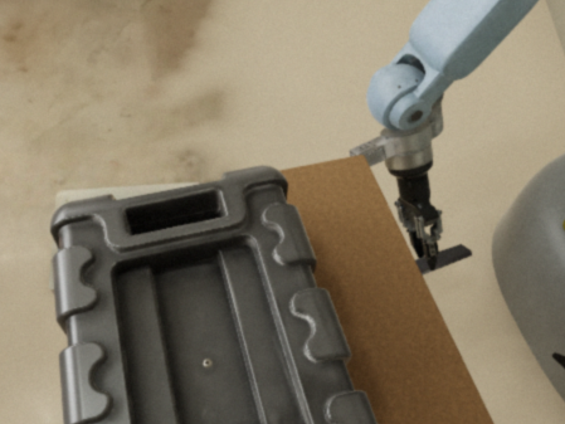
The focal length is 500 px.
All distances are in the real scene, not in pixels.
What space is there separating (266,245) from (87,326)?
0.442 ft

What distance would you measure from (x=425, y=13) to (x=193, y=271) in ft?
1.773

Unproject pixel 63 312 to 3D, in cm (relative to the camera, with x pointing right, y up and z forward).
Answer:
(-14.5, -6.7, 32.4)

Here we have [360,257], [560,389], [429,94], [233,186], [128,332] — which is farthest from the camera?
[560,389]

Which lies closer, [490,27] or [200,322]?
[200,322]

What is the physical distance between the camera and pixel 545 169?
93.1 cm

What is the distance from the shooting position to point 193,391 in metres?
0.334

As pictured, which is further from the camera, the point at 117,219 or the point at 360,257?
the point at 360,257

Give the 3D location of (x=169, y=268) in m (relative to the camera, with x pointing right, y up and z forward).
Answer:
(-0.087, -0.043, 0.379)

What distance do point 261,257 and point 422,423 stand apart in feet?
0.697

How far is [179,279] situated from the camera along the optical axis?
1.233ft

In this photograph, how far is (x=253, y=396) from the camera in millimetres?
337

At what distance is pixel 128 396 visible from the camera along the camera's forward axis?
30.6 centimetres

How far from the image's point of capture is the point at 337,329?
33.9cm

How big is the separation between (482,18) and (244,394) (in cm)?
56.4

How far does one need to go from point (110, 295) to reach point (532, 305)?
76.6 cm

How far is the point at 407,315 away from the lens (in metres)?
0.490

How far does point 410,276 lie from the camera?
0.512 m

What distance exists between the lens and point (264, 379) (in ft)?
1.086

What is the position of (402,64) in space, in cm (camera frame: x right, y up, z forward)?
(17.5, 21.8, 76.6)

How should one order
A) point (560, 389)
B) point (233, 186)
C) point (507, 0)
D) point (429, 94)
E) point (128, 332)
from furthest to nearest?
1. point (560, 389)
2. point (429, 94)
3. point (507, 0)
4. point (233, 186)
5. point (128, 332)

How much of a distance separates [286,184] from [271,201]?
0.025 m

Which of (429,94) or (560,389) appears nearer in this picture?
(429,94)
